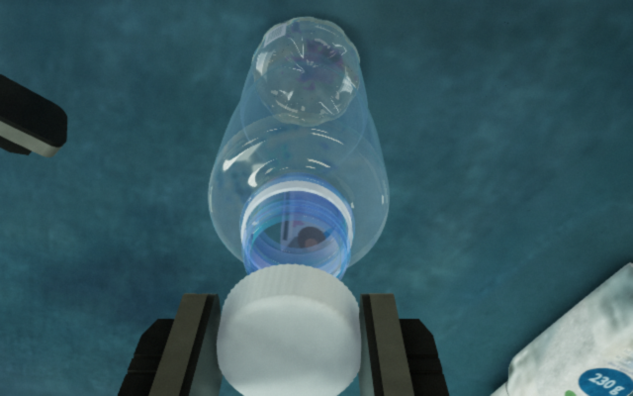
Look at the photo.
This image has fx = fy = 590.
Need the farther of pixel x=0, y=219 and the white bottle cap at x=300, y=316 from the camera.
Answer: pixel x=0, y=219
How far off is the clear plastic bottle at x=303, y=199 from the white bottle cap at x=300, y=316 in meters? Digits only.
Answer: 0.043
how far apart pixel x=376, y=273 and pixel x=102, y=324
In meters, please. Digits only.
Answer: 0.186
Estimate depth: the clear plastic bottle at x=303, y=199. In meters, please. Digits only.
Answer: 0.154
